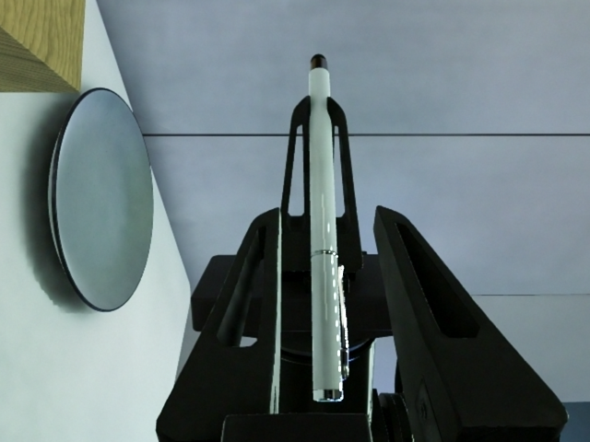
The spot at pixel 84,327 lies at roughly 41.5 cm from the camera.
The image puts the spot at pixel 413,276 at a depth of 9.1 cm.
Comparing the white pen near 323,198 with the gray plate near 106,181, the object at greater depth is the gray plate.
